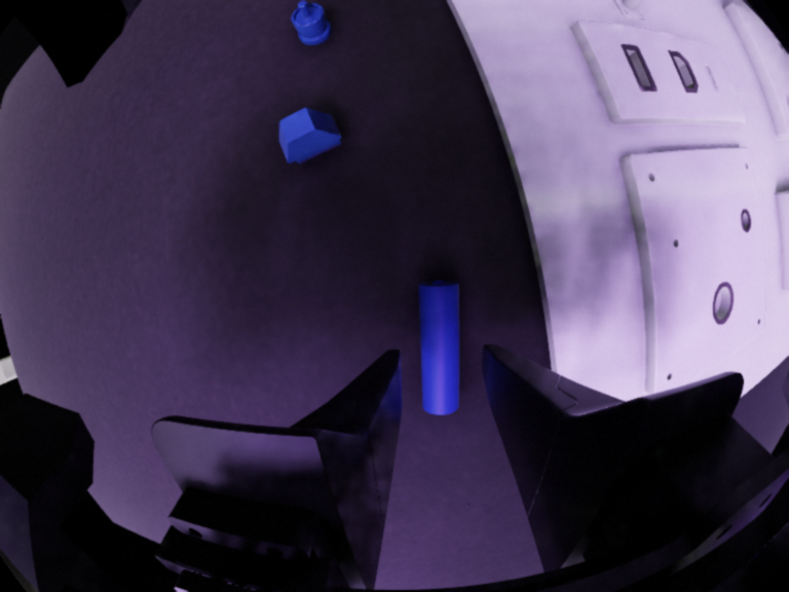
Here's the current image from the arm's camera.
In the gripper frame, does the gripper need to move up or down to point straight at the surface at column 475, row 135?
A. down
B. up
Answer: B
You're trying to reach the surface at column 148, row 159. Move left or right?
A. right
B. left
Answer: B
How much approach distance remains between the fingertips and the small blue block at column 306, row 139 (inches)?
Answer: 0.3in
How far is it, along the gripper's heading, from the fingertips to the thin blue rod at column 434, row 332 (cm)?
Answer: 0.6cm
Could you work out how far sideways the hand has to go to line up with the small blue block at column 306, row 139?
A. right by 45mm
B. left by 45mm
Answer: B
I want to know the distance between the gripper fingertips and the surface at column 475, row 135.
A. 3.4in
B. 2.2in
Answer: A
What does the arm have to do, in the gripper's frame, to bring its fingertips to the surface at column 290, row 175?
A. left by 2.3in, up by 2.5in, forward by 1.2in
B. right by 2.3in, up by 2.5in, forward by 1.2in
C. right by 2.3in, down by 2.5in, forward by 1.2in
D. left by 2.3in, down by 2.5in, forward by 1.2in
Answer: A
